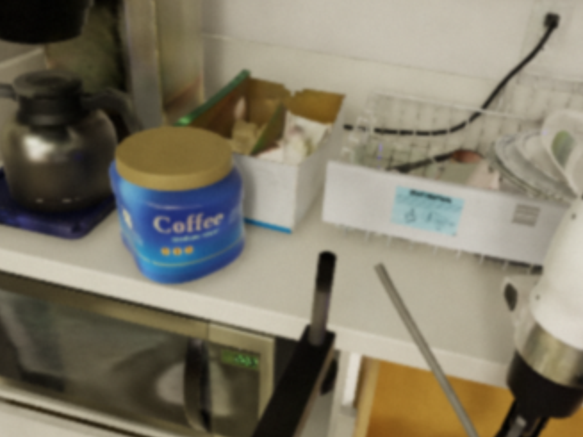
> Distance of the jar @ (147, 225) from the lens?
692 mm
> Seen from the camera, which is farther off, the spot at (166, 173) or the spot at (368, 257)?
the spot at (368, 257)
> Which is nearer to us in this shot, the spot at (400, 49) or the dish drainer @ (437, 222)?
the dish drainer @ (437, 222)
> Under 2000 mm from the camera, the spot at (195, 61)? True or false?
true
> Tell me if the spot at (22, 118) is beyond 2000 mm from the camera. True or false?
false
